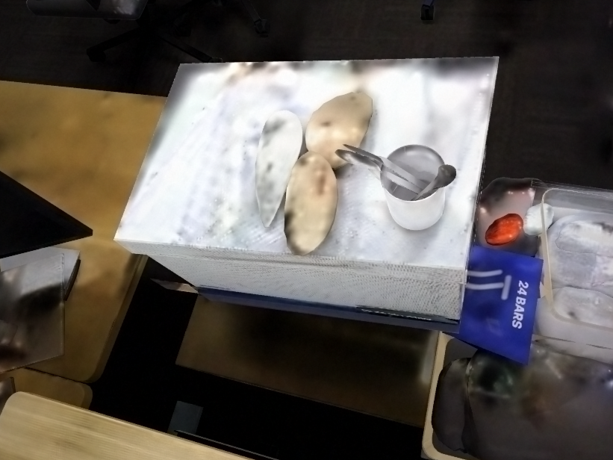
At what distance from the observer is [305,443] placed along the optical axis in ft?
4.866

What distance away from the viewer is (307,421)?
1.505 m

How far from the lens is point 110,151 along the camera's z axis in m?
1.149

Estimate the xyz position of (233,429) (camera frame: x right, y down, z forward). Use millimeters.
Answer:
(-229, 628, 1553)

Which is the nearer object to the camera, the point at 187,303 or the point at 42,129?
the point at 42,129

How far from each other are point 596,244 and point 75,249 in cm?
107.4

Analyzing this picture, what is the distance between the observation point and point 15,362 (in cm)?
98.1

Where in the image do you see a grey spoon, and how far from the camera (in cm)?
(442, 176), 49.8 cm

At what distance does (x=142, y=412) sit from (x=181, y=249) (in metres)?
1.195

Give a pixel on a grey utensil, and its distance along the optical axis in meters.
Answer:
(393, 169), 0.538 meters

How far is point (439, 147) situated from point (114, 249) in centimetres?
72.1

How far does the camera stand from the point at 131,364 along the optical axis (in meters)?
1.728

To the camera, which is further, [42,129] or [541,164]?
[541,164]

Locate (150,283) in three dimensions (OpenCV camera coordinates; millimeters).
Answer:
(-573, 196, 1835)

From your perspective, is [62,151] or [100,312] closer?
[100,312]

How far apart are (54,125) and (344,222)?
935 millimetres

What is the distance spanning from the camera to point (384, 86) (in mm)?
685

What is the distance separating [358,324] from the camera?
104.8 centimetres

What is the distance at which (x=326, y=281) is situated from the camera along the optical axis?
2.336ft
